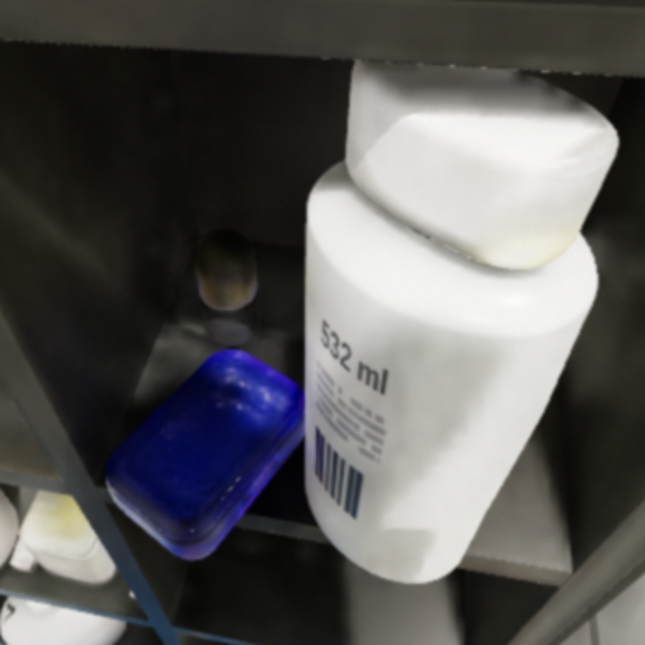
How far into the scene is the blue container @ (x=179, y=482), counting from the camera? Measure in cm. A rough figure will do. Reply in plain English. The blue container @ (x=179, y=482) appears at a camera distance of 29 cm.
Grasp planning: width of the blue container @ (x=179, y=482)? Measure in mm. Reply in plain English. Width-wise, the blue container @ (x=179, y=482) comes in at 64 mm.
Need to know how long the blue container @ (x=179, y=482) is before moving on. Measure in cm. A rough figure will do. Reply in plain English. End to end, the blue container @ (x=179, y=482) spans about 10 cm.
